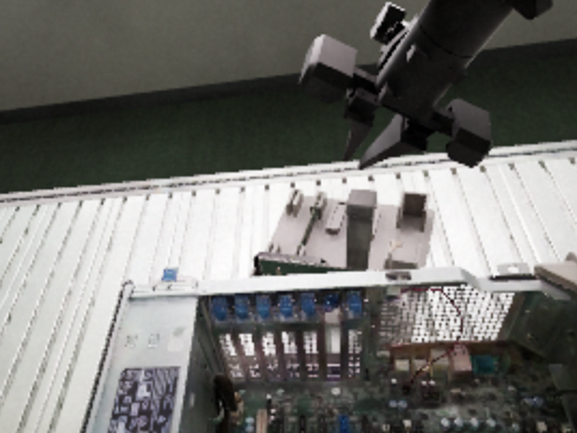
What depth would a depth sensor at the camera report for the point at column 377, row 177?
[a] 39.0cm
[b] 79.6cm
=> [b] 79.6cm
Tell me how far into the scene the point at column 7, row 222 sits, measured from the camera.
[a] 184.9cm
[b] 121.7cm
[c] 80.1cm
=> [c] 80.1cm
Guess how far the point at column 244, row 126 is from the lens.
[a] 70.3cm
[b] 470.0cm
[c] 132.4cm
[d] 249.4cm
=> [d] 249.4cm
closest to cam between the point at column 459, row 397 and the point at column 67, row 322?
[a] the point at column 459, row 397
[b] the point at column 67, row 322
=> [a] the point at column 459, row 397
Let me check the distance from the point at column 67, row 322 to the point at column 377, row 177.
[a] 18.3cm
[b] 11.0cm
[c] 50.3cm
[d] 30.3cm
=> [c] 50.3cm
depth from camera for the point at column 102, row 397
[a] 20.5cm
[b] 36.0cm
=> [b] 36.0cm
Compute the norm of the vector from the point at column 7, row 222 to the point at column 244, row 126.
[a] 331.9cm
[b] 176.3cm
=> [b] 176.3cm
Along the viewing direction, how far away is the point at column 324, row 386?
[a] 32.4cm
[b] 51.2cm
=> [b] 51.2cm
